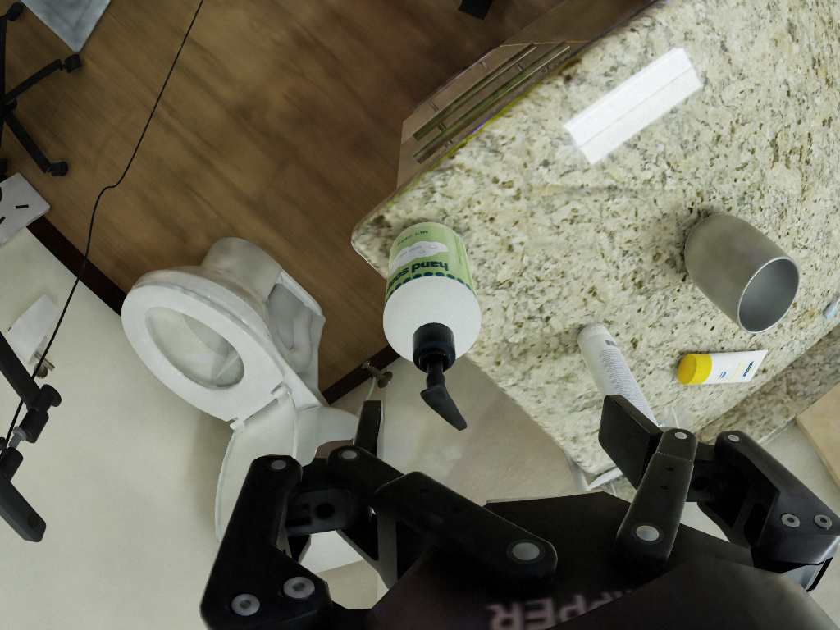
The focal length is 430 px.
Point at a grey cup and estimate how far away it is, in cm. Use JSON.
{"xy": [736, 257], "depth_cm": 29.7}
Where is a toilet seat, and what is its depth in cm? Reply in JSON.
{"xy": [157, 293], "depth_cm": 86.3}
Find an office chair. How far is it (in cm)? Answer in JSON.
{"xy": [36, 155], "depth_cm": 93.2}
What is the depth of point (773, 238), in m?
0.375
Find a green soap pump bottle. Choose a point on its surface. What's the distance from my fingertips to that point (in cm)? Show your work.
Where the fingertips would meet: at (491, 406), depth ≈ 17.1 cm
Green soap pump bottle: at (439, 259), depth ≈ 30.1 cm
Forward = object depth - fingertip depth = 30.1 - 17.1 = 13.0 cm
Right of the fingertips ≈ -1.6 cm
Down from the fingertips ≈ -7.6 cm
Total distance = sqrt(forward^2 + right^2 + down^2) = sqrt(13.0^2 + (-1.6)^2 + (-7.6)^2) = 15.1 cm
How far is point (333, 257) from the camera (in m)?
1.298
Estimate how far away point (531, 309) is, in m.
0.423
